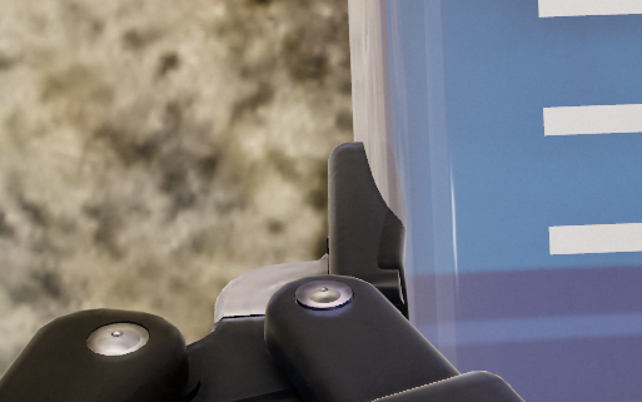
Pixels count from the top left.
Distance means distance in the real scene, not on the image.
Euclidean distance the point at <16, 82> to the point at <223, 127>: 32 millimeters
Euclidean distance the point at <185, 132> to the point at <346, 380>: 100 millimeters
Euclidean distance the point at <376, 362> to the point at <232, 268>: 95 millimeters
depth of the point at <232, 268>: 203 millimeters
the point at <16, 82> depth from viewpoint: 202 millimeters
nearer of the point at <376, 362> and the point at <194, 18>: The point at <376, 362>
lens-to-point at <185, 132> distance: 202 millimeters
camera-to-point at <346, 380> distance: 108 millimeters
